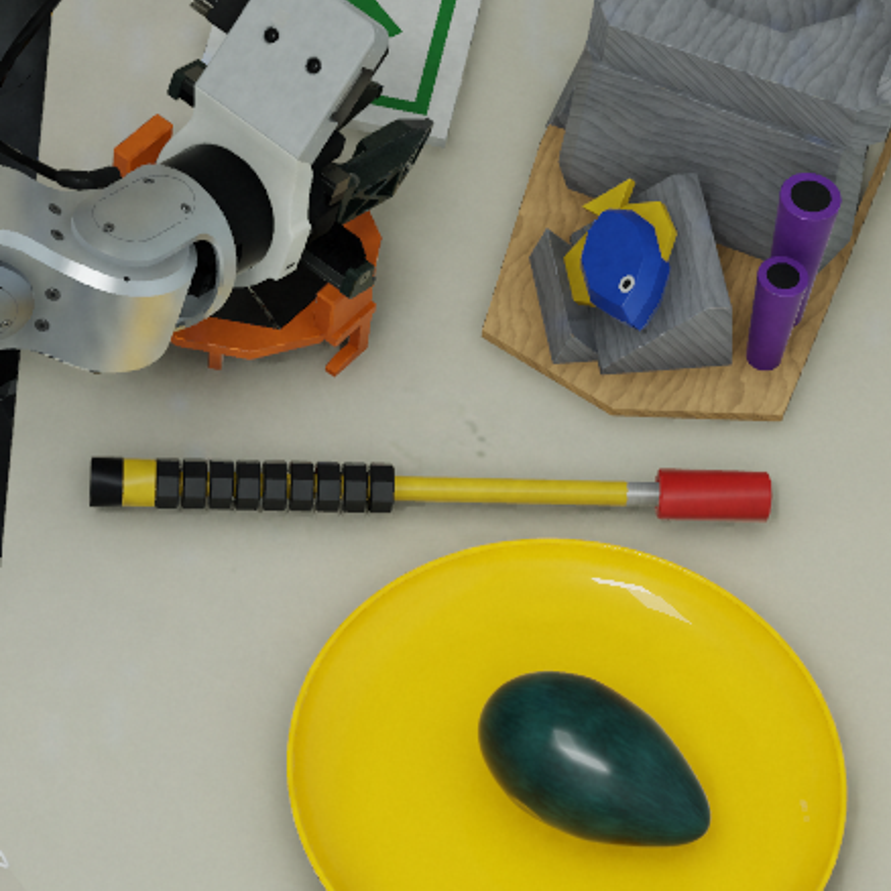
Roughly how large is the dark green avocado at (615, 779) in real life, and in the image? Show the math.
Physical span ≈ 9.1 cm
Edges: (486, 701), (705, 833)
Apparent span = √((705 - 486)² + (833 - 701)²) = 256 px
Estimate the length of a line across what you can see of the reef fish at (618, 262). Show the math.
Physical span ≈ 4.7 cm
Edges: (602, 309), (640, 203)
Apparent span = √((640 - 602)² + (309 - 203)²) = 113 px
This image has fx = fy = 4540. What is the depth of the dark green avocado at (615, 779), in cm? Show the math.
Distance = focal length · physical span / apparent span = 4540 · 9.1 / 256 = 161.4 cm
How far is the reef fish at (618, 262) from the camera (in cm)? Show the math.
Distance = focal length · physical span / apparent span = 4540 · 4.7 / 113 = 188.8 cm
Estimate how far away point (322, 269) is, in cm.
167.1
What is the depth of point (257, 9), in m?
1.626
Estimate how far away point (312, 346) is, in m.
1.764
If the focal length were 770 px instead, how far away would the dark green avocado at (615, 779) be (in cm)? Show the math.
Distance = focal length · physical span / apparent span = 770 · 9.1 / 256 = 27.4 cm
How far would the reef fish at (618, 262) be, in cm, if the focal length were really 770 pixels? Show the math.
Distance = focal length · physical span / apparent span = 770 · 4.7 / 113 = 32.0 cm
